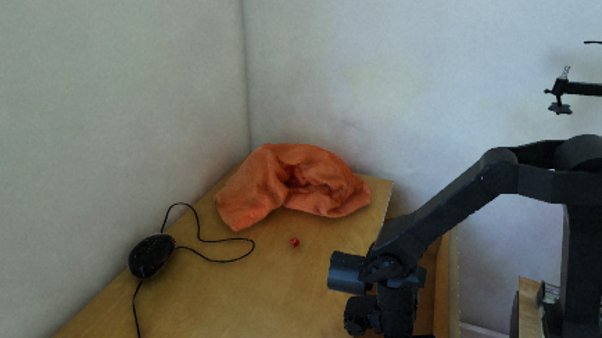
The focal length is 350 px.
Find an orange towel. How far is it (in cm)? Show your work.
Pixel: (279, 183)
Opposite edges: (217, 191), (352, 174)
Size in pixels = √((352 - 217)² + (191 - 174)²) = 136 px
Actual size ≈ 36.0 cm
Distance from the camera = focal length × actual size / size in pixels = 350 × 36.0 / 136 = 92.6 cm
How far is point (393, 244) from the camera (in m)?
0.473
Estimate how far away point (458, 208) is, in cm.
42.5
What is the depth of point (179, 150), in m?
0.866
